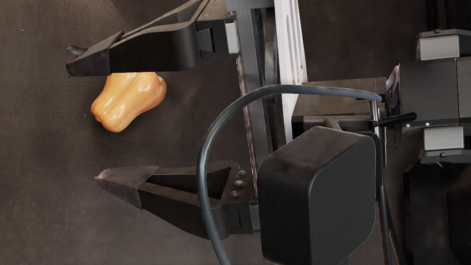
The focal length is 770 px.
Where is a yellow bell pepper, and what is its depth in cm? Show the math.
Location: (117, 109)
Endpoints: (95, 117), (155, 73)
Apparent size = √((155 − 95)² + (117 − 73)²) = 74 px
Actual size ≈ 6.0 cm
Distance = focal length × actual size / apparent size = 770 × 6.0 / 74 = 62.4 cm
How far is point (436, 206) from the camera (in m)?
0.69
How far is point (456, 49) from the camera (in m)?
0.33
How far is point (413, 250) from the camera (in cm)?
67.9
